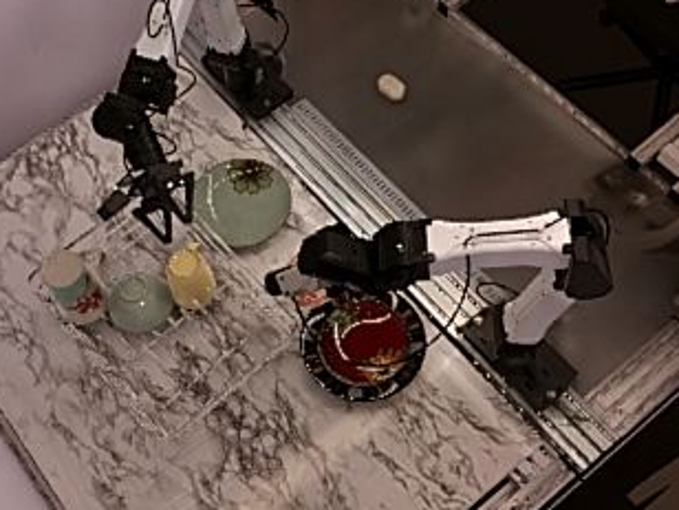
Quick one: depth of the yellow mug located at (195, 268)?
[A] 4.8 feet [B] 2.4 feet
[A]
Is the black rimmed plate located at (340, 389) in front of the spot at pixel (563, 104), as seen from the camera?
[A] No [B] Yes
[B]
the depth at the tall mug located at (67, 270)?
[A] 4.7 feet [B] 2.3 feet
[A]
distance from camera to the spot at pixel (483, 319)?
[A] 5.1 feet [B] 8.8 feet [C] 2.9 feet
[A]
